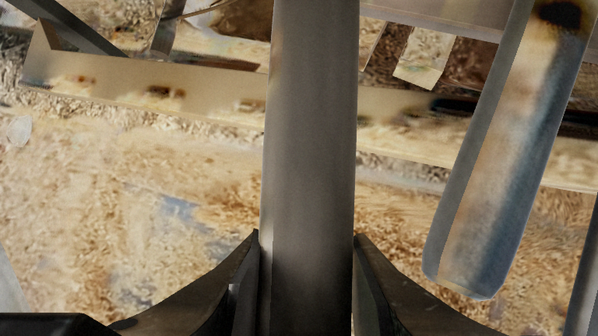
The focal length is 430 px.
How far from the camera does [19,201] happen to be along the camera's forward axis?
3.585 ft

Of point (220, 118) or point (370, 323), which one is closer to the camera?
point (370, 323)

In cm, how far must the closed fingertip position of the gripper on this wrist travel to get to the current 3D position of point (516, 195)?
8.9

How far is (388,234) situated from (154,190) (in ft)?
1.720

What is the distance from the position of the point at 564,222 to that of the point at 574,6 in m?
0.724

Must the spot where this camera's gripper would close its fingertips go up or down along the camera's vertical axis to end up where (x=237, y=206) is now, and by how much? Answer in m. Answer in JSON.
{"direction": "down", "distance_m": 0.063}

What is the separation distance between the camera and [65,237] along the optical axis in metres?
0.978

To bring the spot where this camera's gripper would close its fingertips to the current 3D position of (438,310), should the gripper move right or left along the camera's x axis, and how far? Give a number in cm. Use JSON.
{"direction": "right", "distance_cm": 2.4}

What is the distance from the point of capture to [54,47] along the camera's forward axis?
713 millimetres

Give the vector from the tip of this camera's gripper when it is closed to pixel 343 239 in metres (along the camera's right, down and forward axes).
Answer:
(0.010, 0.000, -0.019)

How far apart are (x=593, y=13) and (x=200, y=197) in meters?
0.848

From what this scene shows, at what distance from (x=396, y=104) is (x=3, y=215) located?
1.085 m

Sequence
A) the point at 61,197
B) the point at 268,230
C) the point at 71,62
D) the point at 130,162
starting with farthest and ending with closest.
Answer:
the point at 61,197
the point at 130,162
the point at 71,62
the point at 268,230

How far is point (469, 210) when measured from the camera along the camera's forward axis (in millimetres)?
172

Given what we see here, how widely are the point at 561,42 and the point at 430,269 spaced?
0.110 metres

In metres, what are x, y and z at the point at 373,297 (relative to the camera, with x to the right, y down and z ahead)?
(0.016, 0.028, 0.092)

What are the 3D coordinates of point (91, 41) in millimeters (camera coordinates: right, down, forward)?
(-396, -241, 815)

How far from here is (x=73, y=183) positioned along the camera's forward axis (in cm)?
104.3

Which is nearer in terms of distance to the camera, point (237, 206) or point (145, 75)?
point (145, 75)

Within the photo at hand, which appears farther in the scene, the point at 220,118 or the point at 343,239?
the point at 220,118

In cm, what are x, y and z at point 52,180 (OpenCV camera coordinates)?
(-62.1, 3.0, 107.7)

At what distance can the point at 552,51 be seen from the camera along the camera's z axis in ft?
0.586

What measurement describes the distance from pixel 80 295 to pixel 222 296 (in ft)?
3.240

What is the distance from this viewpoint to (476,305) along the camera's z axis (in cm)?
86.6

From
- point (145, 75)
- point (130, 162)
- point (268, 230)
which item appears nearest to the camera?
point (268, 230)

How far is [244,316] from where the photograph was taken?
0.332 ft

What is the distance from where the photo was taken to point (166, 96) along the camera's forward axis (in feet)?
1.910
